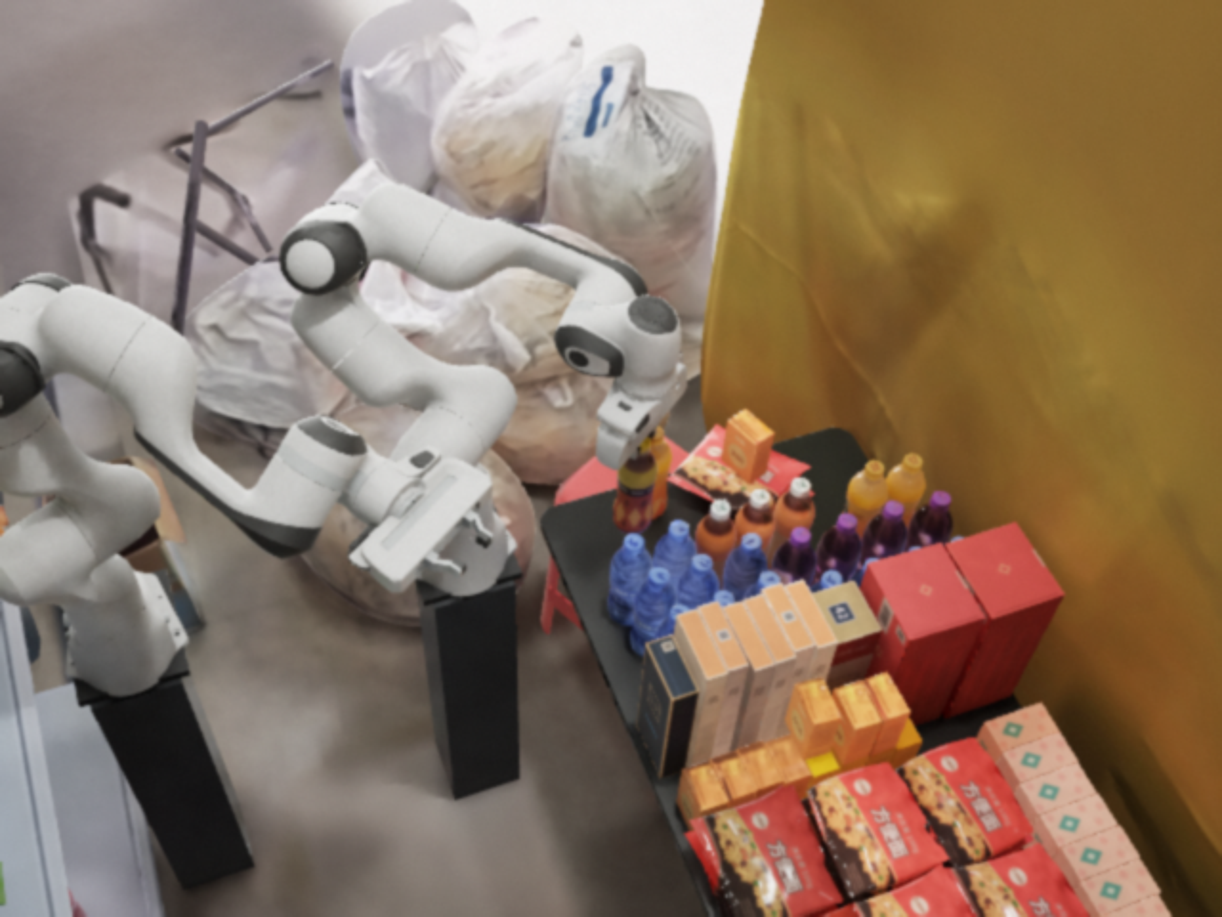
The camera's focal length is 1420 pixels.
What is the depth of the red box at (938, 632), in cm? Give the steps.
Real size ≈ 13.9 cm
Edge pixels: (880, 637), (979, 630)
Apparent size = √((979 − 880)² + (637 − 630)²) = 99 px
Depth = focal length × real size / apparent size = 1420 × 13.9 / 99 = 199.4 cm
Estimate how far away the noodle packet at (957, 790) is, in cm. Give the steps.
Real size ≈ 16.8 cm
Edge pixels: (934, 749), (994, 855)
Apparent size = √((994 − 934)² + (855 − 749)²) = 122 px
Depth = focal length × real size / apparent size = 1420 × 16.8 / 122 = 195.5 cm
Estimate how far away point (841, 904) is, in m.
2.00
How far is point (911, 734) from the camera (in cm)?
210.7
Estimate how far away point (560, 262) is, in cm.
206.6
